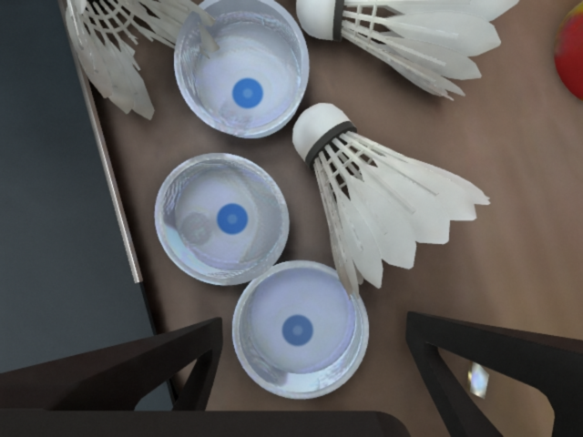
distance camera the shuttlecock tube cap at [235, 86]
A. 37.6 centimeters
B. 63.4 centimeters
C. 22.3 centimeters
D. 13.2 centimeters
D.
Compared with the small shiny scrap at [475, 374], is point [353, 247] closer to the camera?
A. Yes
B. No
A.
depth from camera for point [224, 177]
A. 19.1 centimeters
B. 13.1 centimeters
B.
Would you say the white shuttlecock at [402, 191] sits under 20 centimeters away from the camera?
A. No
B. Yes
B.
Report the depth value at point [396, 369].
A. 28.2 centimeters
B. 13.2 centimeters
B.
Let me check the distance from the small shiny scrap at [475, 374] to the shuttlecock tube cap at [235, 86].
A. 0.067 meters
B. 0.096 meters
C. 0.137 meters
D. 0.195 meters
D.
